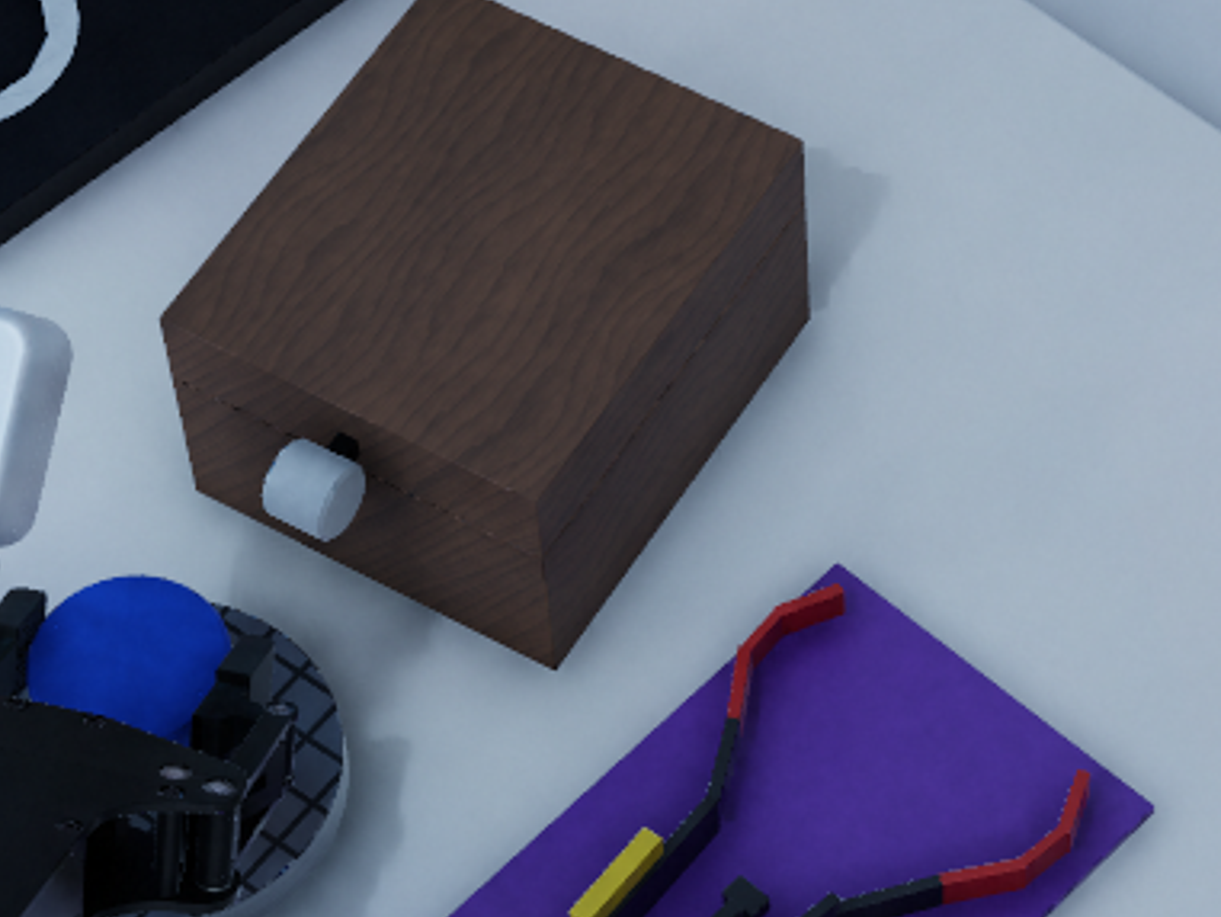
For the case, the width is 4.6 inches.
